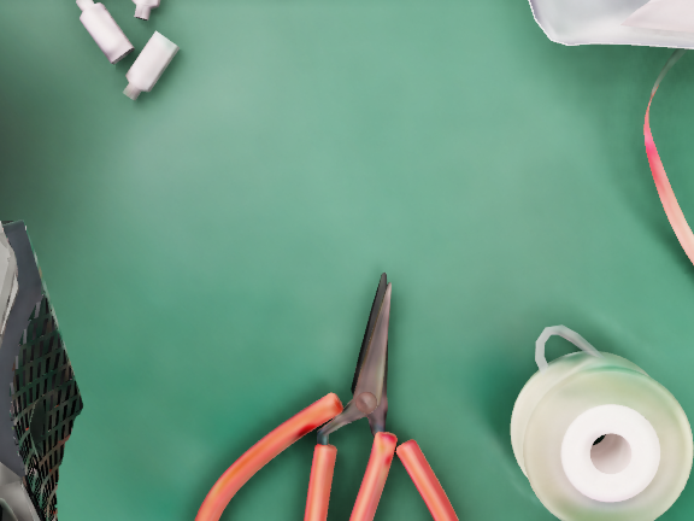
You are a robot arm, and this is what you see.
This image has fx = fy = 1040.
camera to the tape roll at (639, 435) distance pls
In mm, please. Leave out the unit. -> 283
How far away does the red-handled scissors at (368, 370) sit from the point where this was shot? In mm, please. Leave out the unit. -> 311
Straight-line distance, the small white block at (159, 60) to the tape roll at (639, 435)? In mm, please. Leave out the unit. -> 174
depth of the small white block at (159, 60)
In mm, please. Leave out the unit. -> 308
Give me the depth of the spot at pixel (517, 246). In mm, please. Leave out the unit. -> 313
